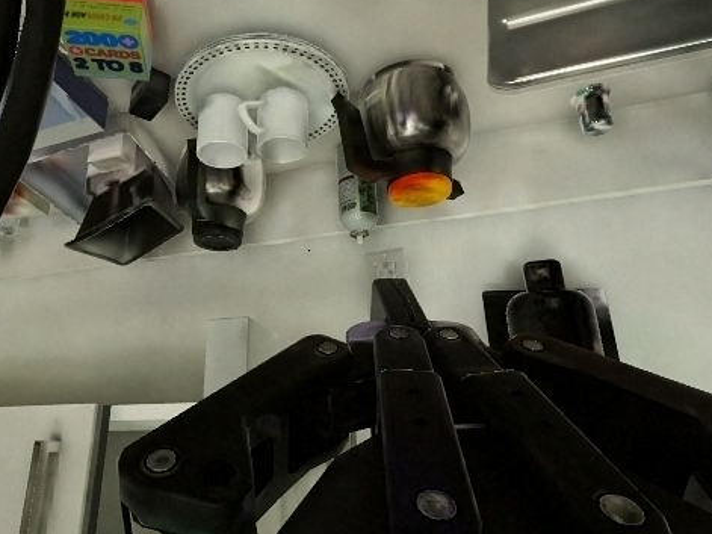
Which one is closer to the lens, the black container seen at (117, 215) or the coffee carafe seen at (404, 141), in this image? That would be the coffee carafe.
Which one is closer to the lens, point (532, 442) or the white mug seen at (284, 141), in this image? That would be point (532, 442).
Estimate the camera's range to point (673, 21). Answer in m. I'd say 0.801 m.
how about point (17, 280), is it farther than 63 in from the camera No
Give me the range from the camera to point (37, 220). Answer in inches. Approximately 44.1 in.
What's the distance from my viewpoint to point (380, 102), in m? Maybe 0.720 m.
